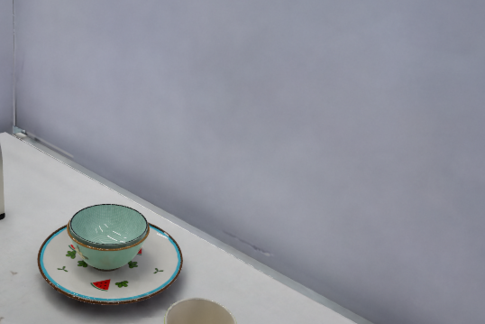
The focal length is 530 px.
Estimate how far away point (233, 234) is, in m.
0.93
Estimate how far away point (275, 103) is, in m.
0.82
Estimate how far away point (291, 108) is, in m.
0.81
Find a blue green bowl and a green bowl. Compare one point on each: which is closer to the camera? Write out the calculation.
Blue green bowl: at (102, 228), depth ≈ 82.8 cm
Green bowl: at (99, 258), depth ≈ 74.0 cm
Comparison: 74.0 < 82.8
Answer: green bowl
